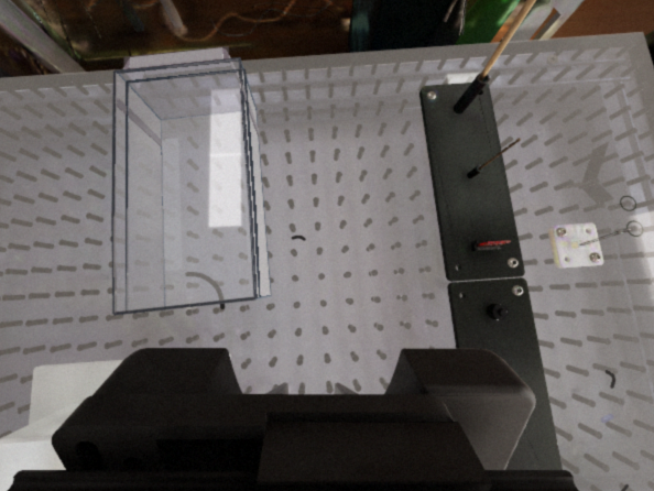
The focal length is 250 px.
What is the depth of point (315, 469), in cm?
3.2
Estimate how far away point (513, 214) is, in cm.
23.9
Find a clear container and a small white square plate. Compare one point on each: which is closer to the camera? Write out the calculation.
Clear container: at (178, 129), depth: about 26.0 cm
Small white square plate: at (571, 237), depth: about 23.5 cm
Depths: 23.5 < 26.0
Closer to the camera: small white square plate
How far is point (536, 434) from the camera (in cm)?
21.2
